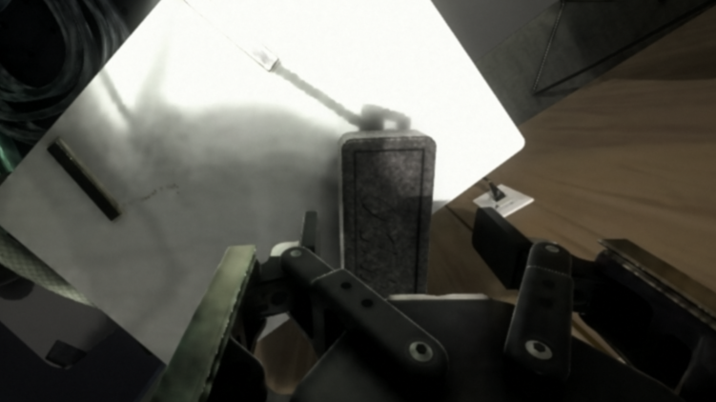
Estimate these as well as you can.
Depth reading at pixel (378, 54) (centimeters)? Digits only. 18.4
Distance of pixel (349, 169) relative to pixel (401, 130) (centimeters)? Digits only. 4.2
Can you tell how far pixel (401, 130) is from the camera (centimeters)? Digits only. 18.9
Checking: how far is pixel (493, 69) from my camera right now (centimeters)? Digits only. 114.5
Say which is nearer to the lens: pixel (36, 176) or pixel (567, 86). pixel (36, 176)
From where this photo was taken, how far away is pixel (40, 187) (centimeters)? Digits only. 18.5
